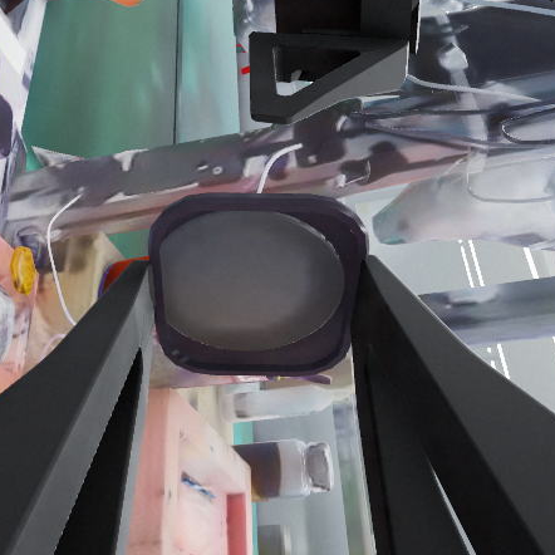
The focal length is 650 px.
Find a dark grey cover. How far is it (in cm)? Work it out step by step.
Position in the image: (235, 305)
Opposite edges: (148, 282), (356, 286)
Size in the image = √((356 - 148)² + (286 - 282)²) = 208 px
True size ≈ 3.5 cm
Depth = focal length × true size / size in the image = 650 × 3.5 / 208 = 10.9 cm
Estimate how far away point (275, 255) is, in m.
0.105
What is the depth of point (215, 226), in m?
0.102
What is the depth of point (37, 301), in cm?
44.7
